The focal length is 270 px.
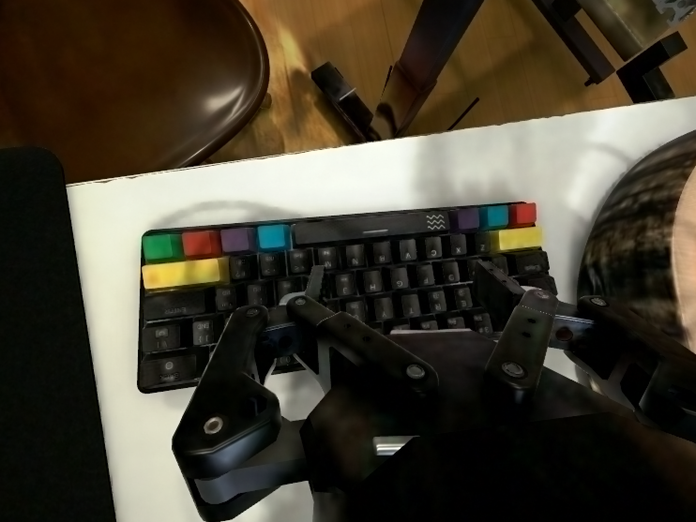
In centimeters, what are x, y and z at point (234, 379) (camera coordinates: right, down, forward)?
(-3.2, 3.3, 7.5)

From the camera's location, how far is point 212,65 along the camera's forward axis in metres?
0.488

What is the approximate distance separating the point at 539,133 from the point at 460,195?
0.102m

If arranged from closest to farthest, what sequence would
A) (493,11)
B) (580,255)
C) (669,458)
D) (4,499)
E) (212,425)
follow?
1. (669,458)
2. (212,425)
3. (4,499)
4. (580,255)
5. (493,11)

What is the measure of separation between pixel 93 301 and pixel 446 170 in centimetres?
28.9

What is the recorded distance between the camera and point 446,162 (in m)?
0.232

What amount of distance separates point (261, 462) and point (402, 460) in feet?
0.136

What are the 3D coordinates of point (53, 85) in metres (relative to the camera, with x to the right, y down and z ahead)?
(-0.498, -0.297, 0.458)

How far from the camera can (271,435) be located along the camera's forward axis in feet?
0.217

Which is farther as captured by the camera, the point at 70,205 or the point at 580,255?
the point at 580,255

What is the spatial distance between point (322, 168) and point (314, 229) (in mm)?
63

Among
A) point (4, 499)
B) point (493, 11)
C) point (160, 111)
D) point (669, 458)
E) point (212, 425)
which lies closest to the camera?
point (669, 458)

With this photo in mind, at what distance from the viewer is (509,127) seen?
0.797 feet

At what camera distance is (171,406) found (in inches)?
7.55

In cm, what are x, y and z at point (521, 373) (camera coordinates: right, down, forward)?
(4.4, 2.9, 6.9)

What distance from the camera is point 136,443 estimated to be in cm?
18.7

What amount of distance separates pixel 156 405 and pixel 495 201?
1.014 feet

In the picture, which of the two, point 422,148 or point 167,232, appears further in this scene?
point 422,148

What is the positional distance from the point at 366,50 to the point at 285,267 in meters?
1.188

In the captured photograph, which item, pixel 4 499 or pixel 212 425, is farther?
pixel 4 499

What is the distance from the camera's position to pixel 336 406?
2.74 inches

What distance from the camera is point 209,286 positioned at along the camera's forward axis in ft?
0.610

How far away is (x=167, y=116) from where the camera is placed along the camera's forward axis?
0.466m
